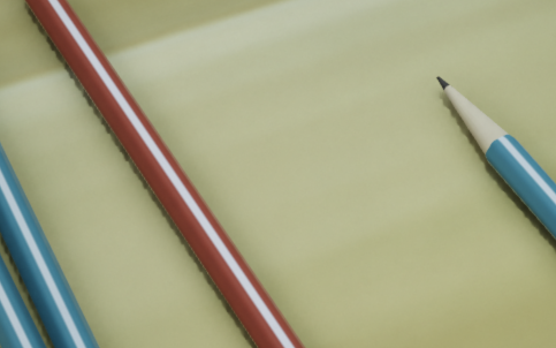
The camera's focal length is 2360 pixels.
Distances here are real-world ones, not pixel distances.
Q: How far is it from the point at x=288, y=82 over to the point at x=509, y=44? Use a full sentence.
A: distance from the point at x=288, y=82 to the point at x=509, y=44 is roughly 4.7 cm
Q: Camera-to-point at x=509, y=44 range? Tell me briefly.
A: The point at x=509, y=44 sits 49.1 cm from the camera.
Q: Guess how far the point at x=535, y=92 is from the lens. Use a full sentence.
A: The z-distance from the camera to the point at x=535, y=92 is 48.2 cm.
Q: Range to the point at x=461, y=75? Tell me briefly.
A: The point at x=461, y=75 sits 48.5 cm from the camera.
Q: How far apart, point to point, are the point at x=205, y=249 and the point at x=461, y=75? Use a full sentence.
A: As the crow flies, the point at x=205, y=249 to the point at x=461, y=75 is 7.2 cm.
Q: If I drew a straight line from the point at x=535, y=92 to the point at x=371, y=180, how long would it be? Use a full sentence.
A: The distance of the point at x=535, y=92 from the point at x=371, y=180 is about 4.1 cm.
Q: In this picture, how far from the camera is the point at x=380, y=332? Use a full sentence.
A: By my estimate, the point at x=380, y=332 is 44.3 cm from the camera.
